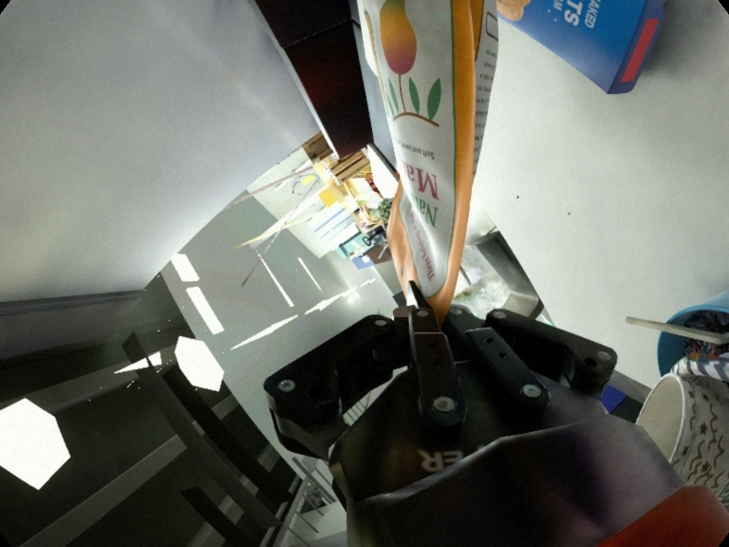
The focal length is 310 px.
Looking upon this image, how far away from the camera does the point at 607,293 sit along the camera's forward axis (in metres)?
0.32

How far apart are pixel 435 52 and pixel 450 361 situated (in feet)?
0.33

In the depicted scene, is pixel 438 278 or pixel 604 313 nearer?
pixel 438 278

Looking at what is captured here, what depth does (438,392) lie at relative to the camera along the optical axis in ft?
0.24

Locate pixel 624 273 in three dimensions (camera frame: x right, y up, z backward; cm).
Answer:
(29.7, -0.1, -26.5)

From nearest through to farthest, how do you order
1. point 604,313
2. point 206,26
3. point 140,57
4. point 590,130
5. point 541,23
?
1. point 541,23
2. point 590,130
3. point 604,313
4. point 140,57
5. point 206,26

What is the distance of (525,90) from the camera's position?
9.70 inches

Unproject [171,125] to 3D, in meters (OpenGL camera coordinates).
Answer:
(-0.954, 0.729, -1.192)

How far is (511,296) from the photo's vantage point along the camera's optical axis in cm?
179.2

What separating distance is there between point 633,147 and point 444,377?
24.8 cm

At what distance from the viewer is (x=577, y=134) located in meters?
0.22

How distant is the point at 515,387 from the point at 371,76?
1578 mm

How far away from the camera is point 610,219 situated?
245mm

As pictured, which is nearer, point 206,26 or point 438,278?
point 438,278

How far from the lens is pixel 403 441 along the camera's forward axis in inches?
2.63

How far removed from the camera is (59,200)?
951mm

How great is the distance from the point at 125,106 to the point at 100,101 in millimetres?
136
